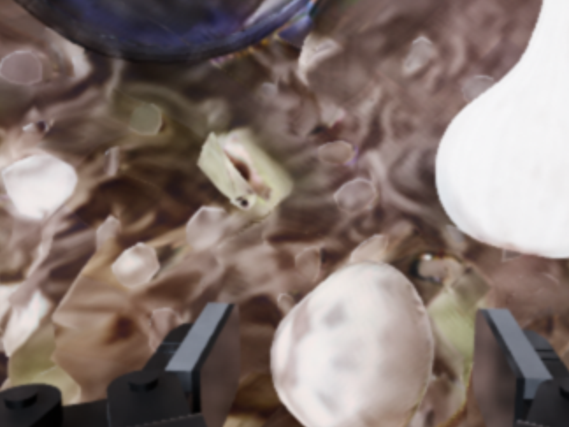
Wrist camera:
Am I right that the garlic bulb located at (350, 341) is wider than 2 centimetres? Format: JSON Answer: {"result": true}
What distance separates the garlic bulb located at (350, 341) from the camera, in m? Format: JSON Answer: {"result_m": 0.14}
